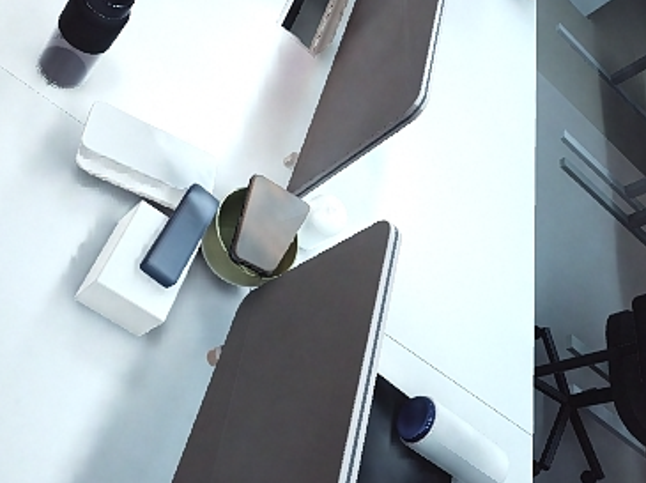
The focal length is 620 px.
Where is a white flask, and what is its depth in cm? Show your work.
Pixel: (420, 427)
Edge pixels: (401, 409), (505, 479)
Apparent span = sqrt((505 - 401)^2 + (479 - 409)^2) = 125 px
Real span ≈ 20.1 cm
Distance from the camera = focal length * real span / apparent span = 620 * 20.1 / 125 = 99.7 cm
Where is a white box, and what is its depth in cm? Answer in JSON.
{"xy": [103, 285], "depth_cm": 74.9}
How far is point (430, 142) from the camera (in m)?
1.471
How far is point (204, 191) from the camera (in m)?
0.874
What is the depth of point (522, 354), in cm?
133.4
